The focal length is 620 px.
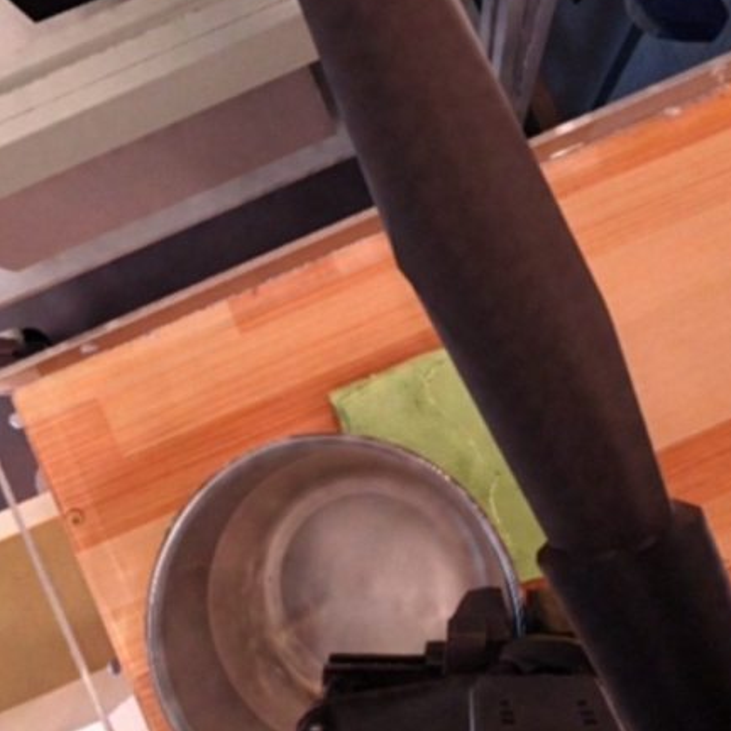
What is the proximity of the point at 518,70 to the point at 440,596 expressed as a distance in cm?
46.0

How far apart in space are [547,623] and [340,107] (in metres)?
0.152

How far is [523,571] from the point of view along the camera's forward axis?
0.256m

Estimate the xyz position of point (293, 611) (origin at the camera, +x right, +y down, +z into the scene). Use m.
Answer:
(-0.025, 0.094, 0.240)

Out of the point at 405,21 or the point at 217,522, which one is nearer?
the point at 405,21

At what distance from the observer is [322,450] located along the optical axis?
21.6 cm

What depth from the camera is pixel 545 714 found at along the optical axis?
11.1cm

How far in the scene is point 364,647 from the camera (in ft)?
0.764

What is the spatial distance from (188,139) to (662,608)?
57.8 centimetres

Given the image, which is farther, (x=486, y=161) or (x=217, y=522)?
(x=217, y=522)

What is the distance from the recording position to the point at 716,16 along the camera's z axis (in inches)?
10.18

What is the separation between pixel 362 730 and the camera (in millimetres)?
131

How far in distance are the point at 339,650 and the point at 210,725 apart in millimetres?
50

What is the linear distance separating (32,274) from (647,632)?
733mm

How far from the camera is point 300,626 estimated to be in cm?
23.9

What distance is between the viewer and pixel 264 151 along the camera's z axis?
60.9cm

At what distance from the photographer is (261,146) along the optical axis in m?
0.597

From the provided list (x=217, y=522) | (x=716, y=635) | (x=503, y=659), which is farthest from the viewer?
(x=217, y=522)

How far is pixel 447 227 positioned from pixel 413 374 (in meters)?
0.246

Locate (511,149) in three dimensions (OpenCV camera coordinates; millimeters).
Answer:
(5, -8, 22)

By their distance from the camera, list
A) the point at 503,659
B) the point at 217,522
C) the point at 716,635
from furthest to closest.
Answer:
the point at 217,522 → the point at 503,659 → the point at 716,635

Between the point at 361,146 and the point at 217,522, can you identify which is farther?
the point at 217,522

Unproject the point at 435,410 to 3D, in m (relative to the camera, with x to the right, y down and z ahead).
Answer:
(0.033, 0.020, 0.266)
